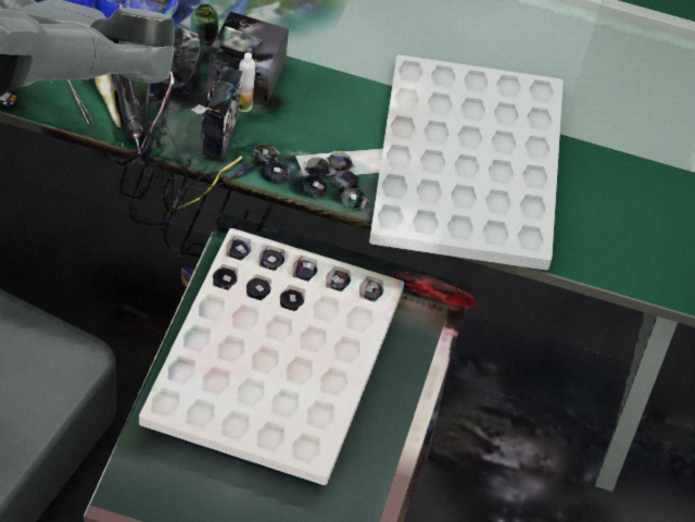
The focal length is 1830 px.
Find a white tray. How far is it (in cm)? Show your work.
Position in the image: (281, 393)
Endpoints: (185, 319), (363, 389)
Apparent span = sqrt((363 - 185)^2 + (389 - 319)^2) = 191 px
Physical span ≈ 35.1 cm
Distance from the camera = focal length * physical span / apparent span = 1830 * 35.1 / 191 = 336.3 cm
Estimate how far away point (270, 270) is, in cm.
341.2
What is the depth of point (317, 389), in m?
3.24
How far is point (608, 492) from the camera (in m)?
3.96
